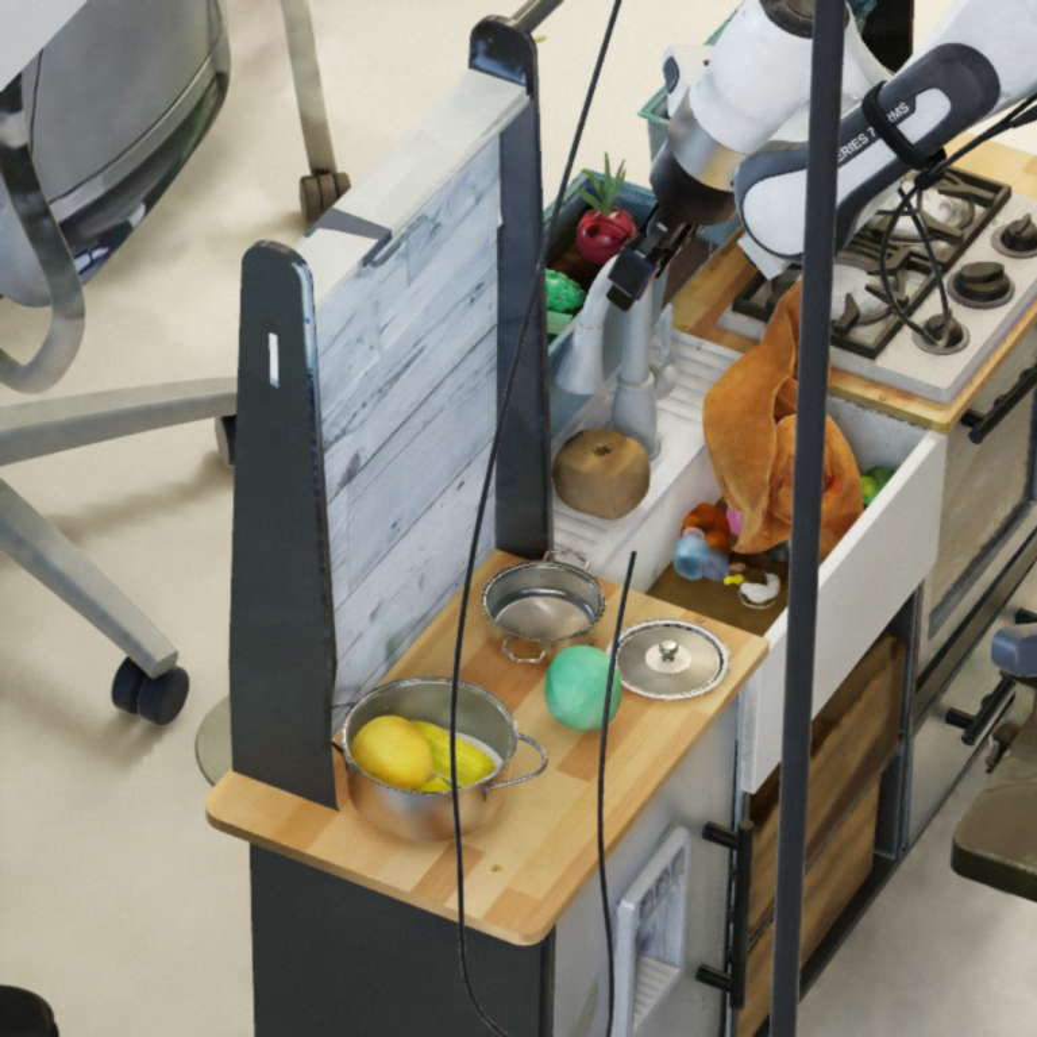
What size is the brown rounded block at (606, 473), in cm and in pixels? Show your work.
Real size ≈ 8.2 cm
Edges: (553, 458), (649, 486)
Apparent size = √((649 - 553)² + (486 - 458)²) = 100 px
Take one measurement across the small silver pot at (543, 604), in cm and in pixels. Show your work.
Real size ≈ 9.8 cm
Edges: (488, 630), (599, 584)
Apparent size = √((599 - 488)² + (630 - 584)²) = 120 px
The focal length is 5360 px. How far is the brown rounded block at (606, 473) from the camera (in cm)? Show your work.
Distance from the camera = focal length × real size / apparent size = 5360 × 8.2 / 100 = 439.5 cm
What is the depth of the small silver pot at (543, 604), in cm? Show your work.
Distance from the camera = focal length × real size / apparent size = 5360 × 9.8 / 120 = 437.7 cm
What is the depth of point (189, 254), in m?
5.637
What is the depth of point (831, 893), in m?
4.757
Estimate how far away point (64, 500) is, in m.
5.317
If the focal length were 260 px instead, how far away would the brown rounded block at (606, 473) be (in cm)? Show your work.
Distance from the camera = focal length × real size / apparent size = 260 × 8.2 / 100 = 21.3 cm
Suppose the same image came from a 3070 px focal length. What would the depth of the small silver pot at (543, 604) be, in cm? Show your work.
Distance from the camera = focal length × real size / apparent size = 3070 × 9.8 / 120 = 250.7 cm
